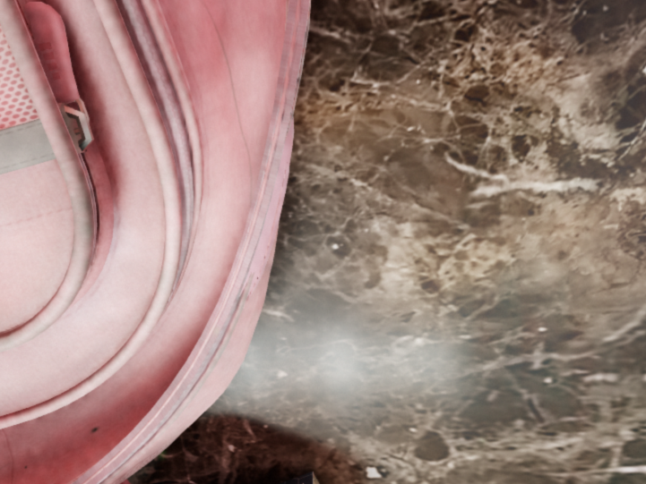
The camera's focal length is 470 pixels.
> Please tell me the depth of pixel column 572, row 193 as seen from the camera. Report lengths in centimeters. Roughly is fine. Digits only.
18
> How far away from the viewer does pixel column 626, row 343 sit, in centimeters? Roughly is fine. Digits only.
20
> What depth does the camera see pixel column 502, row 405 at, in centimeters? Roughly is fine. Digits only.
21
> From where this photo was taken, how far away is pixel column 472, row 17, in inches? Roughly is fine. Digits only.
6
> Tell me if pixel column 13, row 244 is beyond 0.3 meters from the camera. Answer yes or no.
No
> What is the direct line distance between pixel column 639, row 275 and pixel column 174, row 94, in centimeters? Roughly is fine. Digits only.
19
